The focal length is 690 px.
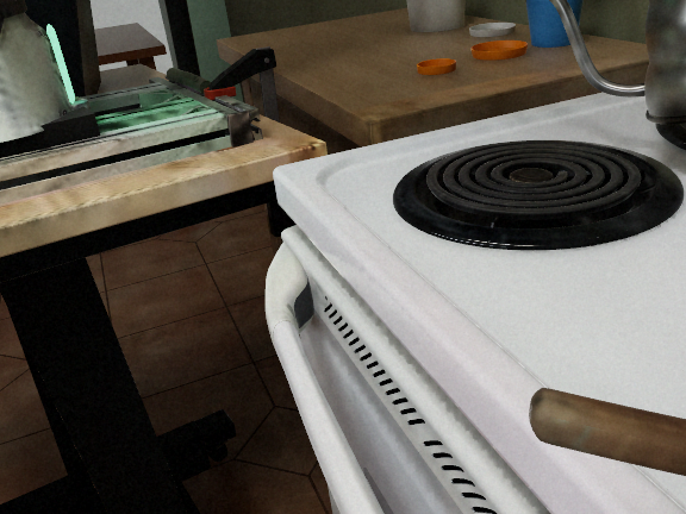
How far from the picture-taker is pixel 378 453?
0.482m

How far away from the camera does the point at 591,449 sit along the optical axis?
0.514ft

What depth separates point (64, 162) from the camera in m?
0.685

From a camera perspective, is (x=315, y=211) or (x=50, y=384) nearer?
(x=315, y=211)

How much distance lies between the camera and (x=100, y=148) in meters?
0.697

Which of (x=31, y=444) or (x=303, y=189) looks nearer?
(x=303, y=189)

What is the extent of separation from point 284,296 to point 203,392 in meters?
1.389

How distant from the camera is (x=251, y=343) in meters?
2.007

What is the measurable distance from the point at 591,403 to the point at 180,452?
1.284 metres

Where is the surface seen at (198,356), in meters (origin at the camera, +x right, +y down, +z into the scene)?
(-0.410, 0.282, 1.982)

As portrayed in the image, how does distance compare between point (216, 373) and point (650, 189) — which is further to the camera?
point (216, 373)

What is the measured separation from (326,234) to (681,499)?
279mm

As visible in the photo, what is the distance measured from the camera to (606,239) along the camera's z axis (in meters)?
0.390

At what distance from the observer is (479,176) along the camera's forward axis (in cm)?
46.8

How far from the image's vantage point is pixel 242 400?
177.2 centimetres

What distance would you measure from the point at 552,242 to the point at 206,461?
3.748 ft

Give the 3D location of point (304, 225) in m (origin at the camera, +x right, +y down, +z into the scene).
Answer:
(-0.028, -0.023, 0.510)

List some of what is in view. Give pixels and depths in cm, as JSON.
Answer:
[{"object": "small orange container", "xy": [423, 66], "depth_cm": 106.3}, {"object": "shallow orange container", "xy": [494, 46], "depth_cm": 113.5}]
